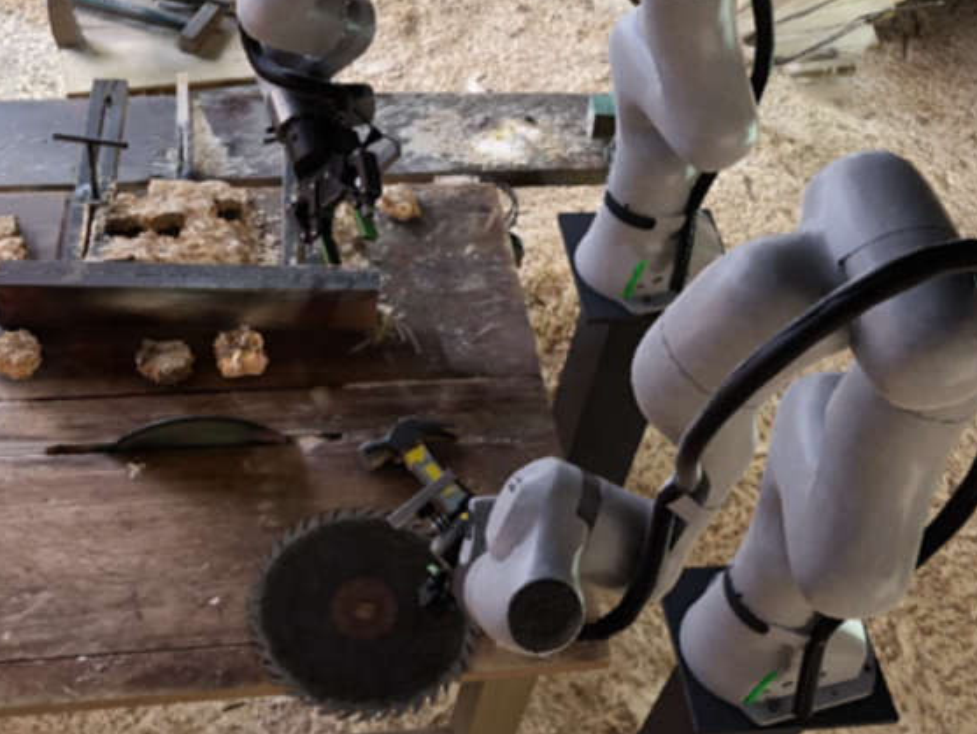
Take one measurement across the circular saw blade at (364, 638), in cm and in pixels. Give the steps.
True span ≈ 26.4 cm
Opposite edges: (309, 521), (401, 716)
Span in pixels = √((401 - 309)² + (716 - 521)²) = 216 px
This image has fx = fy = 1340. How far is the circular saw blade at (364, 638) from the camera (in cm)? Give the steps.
Depth = focal length × true span / span in pixels = 1340 × 26.4 / 216 = 163.8 cm
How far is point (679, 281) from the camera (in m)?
1.81
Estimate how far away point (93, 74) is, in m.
2.57
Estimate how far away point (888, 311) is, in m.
0.98
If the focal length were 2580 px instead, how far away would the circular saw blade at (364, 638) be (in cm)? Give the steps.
Depth = focal length × true span / span in pixels = 2580 × 26.4 / 216 = 315.3 cm
